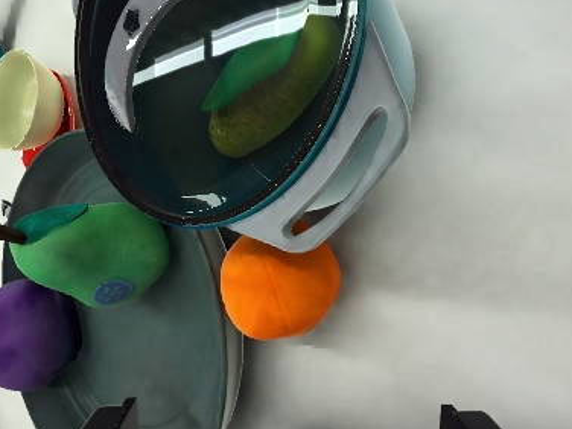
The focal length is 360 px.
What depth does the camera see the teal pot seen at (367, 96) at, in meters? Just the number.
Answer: 0.084
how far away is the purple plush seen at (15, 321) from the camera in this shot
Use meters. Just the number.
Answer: 0.244
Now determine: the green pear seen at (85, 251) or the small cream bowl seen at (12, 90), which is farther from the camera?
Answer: small cream bowl
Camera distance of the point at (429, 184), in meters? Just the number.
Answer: 0.154
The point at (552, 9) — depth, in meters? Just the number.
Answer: 0.131
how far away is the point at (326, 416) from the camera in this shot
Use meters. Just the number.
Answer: 0.183
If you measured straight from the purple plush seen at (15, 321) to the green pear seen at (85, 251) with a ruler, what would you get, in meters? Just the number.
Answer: 0.130
